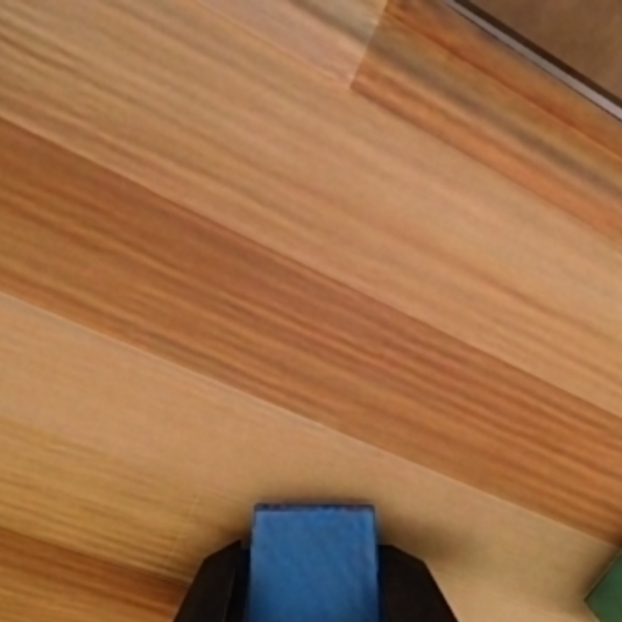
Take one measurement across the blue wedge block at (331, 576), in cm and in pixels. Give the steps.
Real span ≈ 2.9 cm
Opposite edges: (249, 576), (378, 577)
Span in the image = √((378 − 249)² + (577 − 576)²) = 129 px
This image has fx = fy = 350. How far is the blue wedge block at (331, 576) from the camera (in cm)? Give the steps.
Depth = focal length × real span ÷ span in the image = 350 × 2.9 ÷ 129 = 7.9 cm
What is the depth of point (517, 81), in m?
0.060
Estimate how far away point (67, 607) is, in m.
0.095
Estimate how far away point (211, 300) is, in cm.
7.1
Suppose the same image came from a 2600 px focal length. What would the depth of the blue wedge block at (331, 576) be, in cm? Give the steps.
Depth = focal length × real span ÷ span in the image = 2600 × 2.9 ÷ 129 = 58.4 cm
